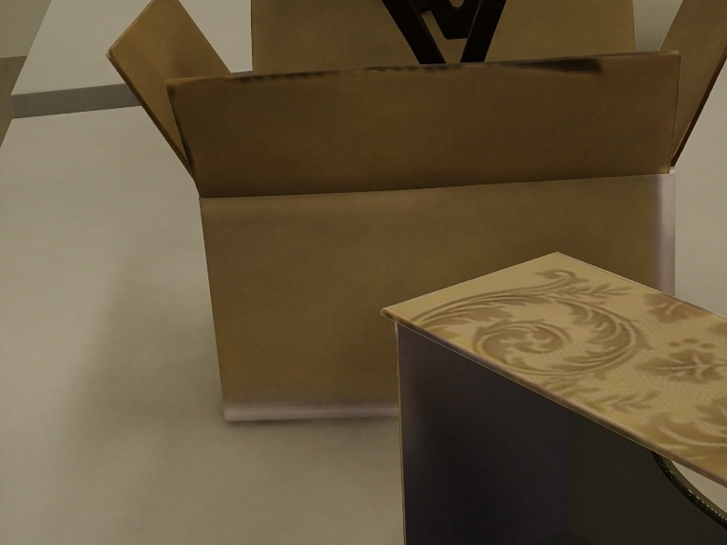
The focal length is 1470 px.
Q1. How far off is the surface at x=321, y=336 from whoever took this picture?
(a) 67.1 cm (b) 21.8 cm (c) 117.8 cm (d) 38.2 cm
A1. (a) 67.1 cm

Q2. Say the depth of the surface at x=650, y=539.
(a) 54.7 cm (b) 81.2 cm
A2. (a) 54.7 cm

Q3. In terms of distance to the camera, which is greater: the surface at x=182, y=82 or the surface at x=322, y=46?
(a) the surface at x=322, y=46 (b) the surface at x=182, y=82
A3. (a) the surface at x=322, y=46

Q4. Which lies at the greater depth: the surface at x=582, y=37 or the surface at x=400, y=299?
(a) the surface at x=400, y=299 (b) the surface at x=582, y=37
A4. (b) the surface at x=582, y=37

Q5. Tell me the distance between the camera and the surface at x=263, y=100.
(a) 38.4 cm (b) 59.5 cm
A5. (b) 59.5 cm

Q6. Estimate how far the surface at x=321, y=336 lies from the surface at x=400, y=299 in the physical scene.
(a) 5.8 cm (b) 2.1 cm (c) 2.9 cm (d) 4.1 cm
A6. (d) 4.1 cm

